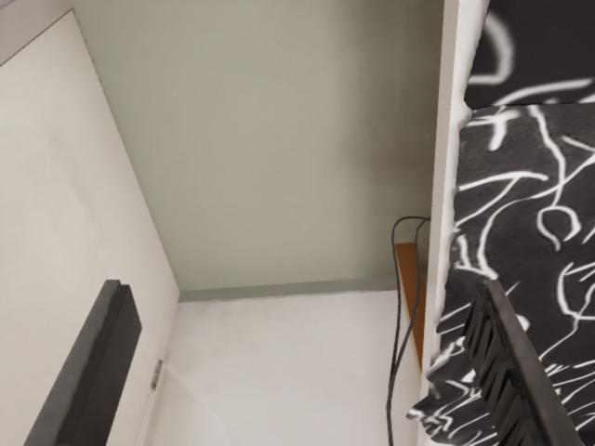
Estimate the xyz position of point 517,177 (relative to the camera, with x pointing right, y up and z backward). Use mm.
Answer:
(119, 24, -270)

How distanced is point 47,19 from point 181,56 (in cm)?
25.7

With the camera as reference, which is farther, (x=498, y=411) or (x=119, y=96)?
(x=119, y=96)

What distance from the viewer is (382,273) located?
144.3 centimetres

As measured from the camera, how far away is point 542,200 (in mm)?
280

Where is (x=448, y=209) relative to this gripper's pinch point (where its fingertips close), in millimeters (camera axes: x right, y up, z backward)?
(88, 32, -149)

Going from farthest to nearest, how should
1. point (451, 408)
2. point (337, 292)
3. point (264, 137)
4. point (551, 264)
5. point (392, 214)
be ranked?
point (337, 292)
point (392, 214)
point (264, 137)
point (451, 408)
point (551, 264)

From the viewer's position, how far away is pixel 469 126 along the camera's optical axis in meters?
0.254

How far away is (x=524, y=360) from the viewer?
11.8 centimetres

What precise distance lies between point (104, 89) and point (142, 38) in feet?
0.506

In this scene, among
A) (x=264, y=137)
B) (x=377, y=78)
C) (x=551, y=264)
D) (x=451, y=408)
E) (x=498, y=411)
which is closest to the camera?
(x=498, y=411)

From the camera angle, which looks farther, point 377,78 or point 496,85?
point 377,78

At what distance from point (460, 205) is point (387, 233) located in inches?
42.31

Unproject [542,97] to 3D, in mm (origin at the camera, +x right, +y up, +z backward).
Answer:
(119, 61, -243)

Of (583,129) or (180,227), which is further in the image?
(180,227)

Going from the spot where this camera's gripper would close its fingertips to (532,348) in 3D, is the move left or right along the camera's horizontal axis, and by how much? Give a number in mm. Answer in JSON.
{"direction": "right", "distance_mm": 56}

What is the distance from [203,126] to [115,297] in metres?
1.062

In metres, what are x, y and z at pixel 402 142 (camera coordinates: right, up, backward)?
(0.245, 0.188, -1.173)

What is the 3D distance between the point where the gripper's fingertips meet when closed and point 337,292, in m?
1.297

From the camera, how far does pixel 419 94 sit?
1097 mm

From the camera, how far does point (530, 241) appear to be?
299 millimetres

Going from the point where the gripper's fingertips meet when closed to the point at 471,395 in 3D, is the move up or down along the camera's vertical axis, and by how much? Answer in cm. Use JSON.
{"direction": "down", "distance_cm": 11.4}

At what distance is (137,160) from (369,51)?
23.70 inches

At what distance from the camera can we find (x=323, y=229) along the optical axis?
1342 mm

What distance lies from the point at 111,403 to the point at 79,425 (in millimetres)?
18

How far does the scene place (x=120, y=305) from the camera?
13.3 centimetres

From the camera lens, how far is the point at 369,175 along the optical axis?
1.232m
